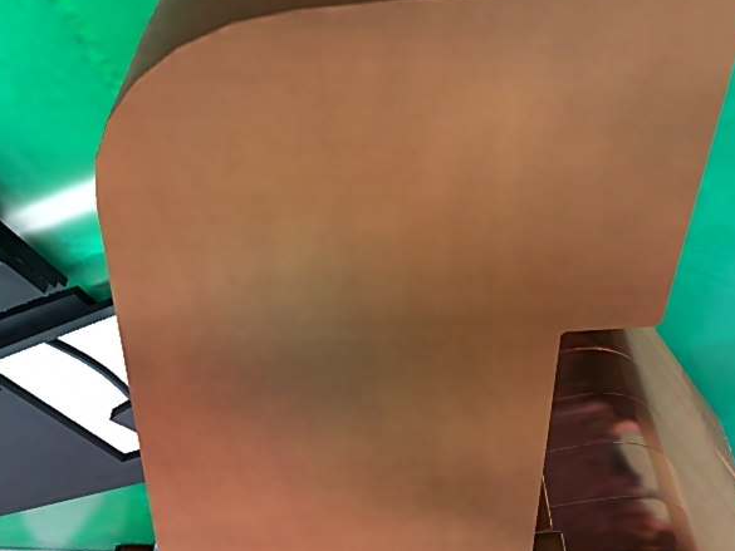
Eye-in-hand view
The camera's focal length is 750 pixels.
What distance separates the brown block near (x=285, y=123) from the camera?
54mm

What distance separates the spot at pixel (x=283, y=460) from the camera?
94mm

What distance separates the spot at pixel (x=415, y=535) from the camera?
110mm

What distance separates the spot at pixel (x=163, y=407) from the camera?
84mm

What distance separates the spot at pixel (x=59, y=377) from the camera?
303mm

